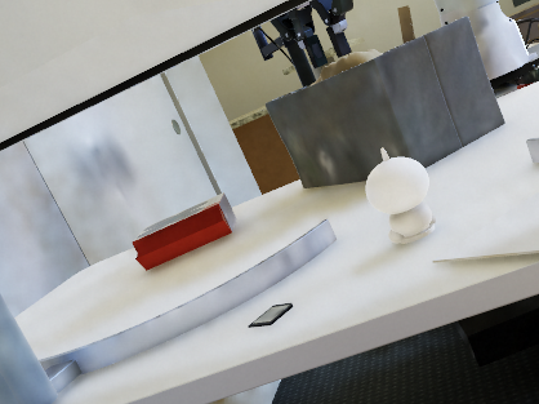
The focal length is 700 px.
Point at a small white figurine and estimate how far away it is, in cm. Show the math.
Position in the image: (408, 178)
Edge pixels: (392, 157), (407, 242)
Size in the image = √((407 − 392)² + (242 − 157)²) = 86 px
Real size ≈ 6.5 cm
Distance from the camera = focal length × real size / size in the image = 700 × 6.5 / 86 = 52.9 cm
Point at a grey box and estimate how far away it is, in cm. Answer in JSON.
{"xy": [457, 103], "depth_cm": 79.5}
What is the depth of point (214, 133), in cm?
274.9
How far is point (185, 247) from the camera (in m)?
0.918
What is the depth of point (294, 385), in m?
2.470
